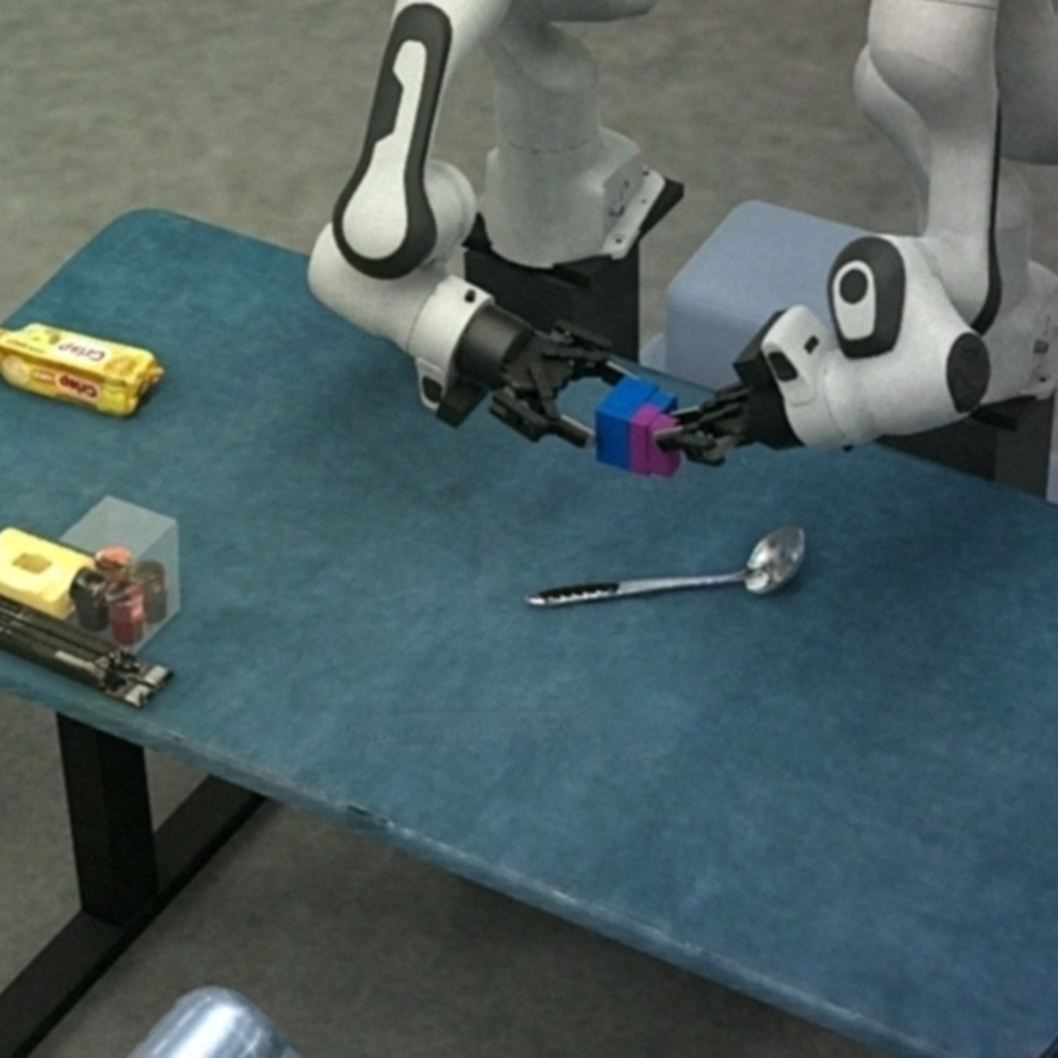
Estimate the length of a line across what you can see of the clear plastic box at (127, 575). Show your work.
Actual size ≈ 11.7 cm
Endpoints: (59, 575), (179, 575)
Size in the image = 179 - 59 = 120 px
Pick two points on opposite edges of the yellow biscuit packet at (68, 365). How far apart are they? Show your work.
Actual size ≈ 6.9 cm
Endpoints: (59, 398), (77, 335)
Size in the image = √((77 - 59)² + (398 - 335)²) = 66 px
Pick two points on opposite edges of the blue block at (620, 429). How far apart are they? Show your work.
Actual size ≈ 9.4 cm
Endpoints: (596, 461), (656, 384)
Size in the image = √((656 - 596)² + (461 - 384)²) = 98 px
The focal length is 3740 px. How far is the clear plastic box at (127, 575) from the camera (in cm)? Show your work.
Depth = focal length × actual size / size in the image = 3740 × 11.7 / 120 = 364.6 cm
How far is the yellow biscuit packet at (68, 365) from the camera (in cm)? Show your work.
Depth = focal length × actual size / size in the image = 3740 × 6.9 / 66 = 391.0 cm
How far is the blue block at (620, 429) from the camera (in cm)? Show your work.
Depth = focal length × actual size / size in the image = 3740 × 9.4 / 98 = 358.7 cm
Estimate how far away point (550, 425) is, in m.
3.557
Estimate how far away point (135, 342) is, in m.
4.012
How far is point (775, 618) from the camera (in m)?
3.589
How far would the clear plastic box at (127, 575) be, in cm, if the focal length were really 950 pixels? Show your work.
Depth = focal length × actual size / size in the image = 950 × 11.7 / 120 = 92.6 cm
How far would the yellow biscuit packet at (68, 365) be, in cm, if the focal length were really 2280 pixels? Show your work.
Depth = focal length × actual size / size in the image = 2280 × 6.9 / 66 = 238.4 cm
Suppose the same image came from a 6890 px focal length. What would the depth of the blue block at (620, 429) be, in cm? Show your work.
Depth = focal length × actual size / size in the image = 6890 × 9.4 / 98 = 660.9 cm
